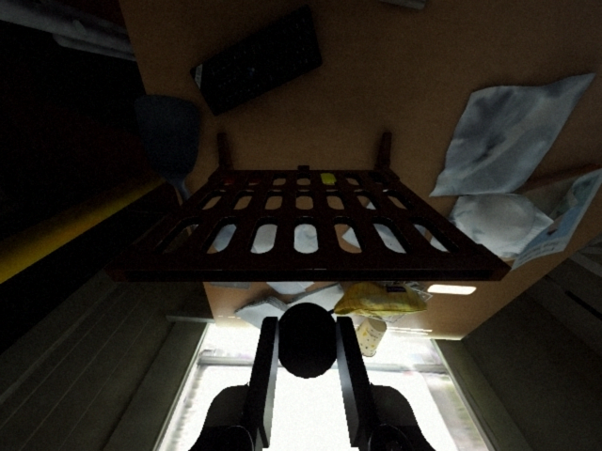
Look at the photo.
Measured end to end, the black remote is approximately 15.8cm.
The z-distance from the camera to the dark game disc located at (298,334) is 9.4cm.
The black remote sits 23.9cm from the camera.
In camera coordinates, the yellow pouch has a depth of 41.7cm.
The physical width of the dark game disc located at (298,334) comes out to 2.9cm.
